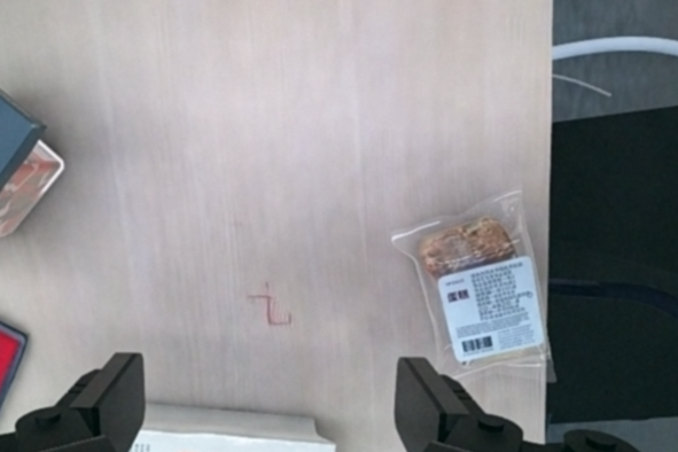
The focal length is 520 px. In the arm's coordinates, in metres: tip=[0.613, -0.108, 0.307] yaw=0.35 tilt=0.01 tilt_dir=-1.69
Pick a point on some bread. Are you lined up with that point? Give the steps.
Bread: at (469, 328)
Going straight down, the gripper lands at: (274, 240)
Gap right in the image ≈ 0.145 m
Gap up in the image ≈ -0.055 m
Image right, in the arm's axes = (cos(yaw), sin(yaw)) = (cos(0.35), sin(0.35)) = (0.939, 0.343)
Image up, in the arm's axes = (-sin(yaw), cos(yaw)) = (-0.343, 0.939)
Move = gap right · image right + gap up · image up = 0.145 · (0.939, 0.343) + (-0.055) · (-0.343, 0.939) = (0.155, -0.002) m
New position = tip + move = (0.613, -0.108) + (0.155, -0.002) = (0.768, -0.110) m
Length of the move = √(0.155² + (-0.002)²) = 0.155 m
Lined up (within 0.02 m)? 0.155 ≥ 0.02, so no
